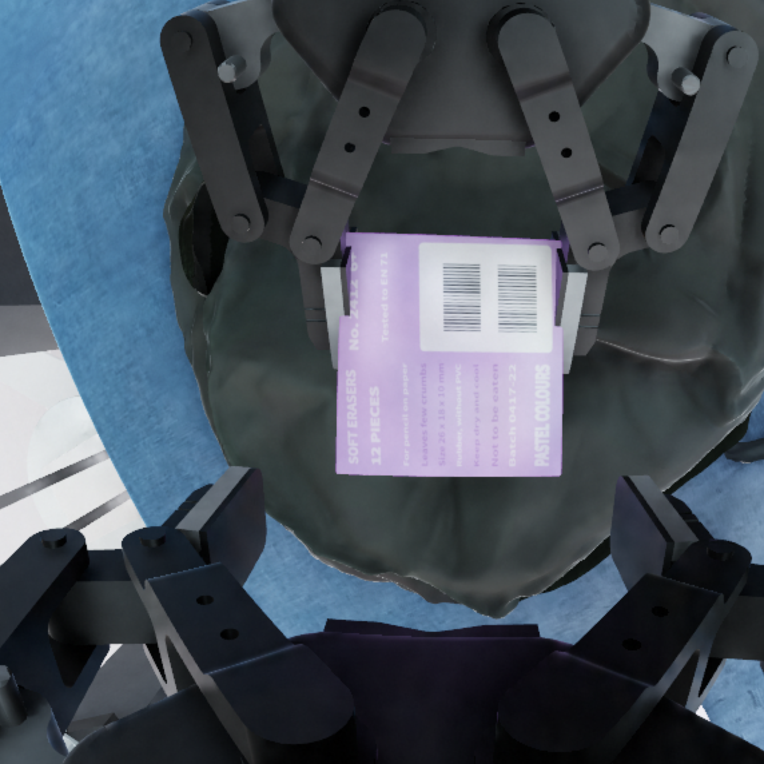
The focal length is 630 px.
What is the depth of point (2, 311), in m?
0.481
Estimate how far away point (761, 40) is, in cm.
29.8
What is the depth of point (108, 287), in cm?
36.2
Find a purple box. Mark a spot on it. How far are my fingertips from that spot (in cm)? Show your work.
Where the fingertips would meet: at (438, 502), depth ~ 15.0 cm
Purple box: at (445, 367), depth ~ 16.9 cm
Ahead = object depth - fingertip depth = 16.9 - 15.0 = 1.9 cm
Right of the fingertips ~ 0.2 cm
Down from the fingertips ~ -3.2 cm
Distance = sqrt(ahead**2 + right**2 + down**2) = sqrt(1.9**2 + 0.2**2 + (-3.2)**2) = 3.7 cm
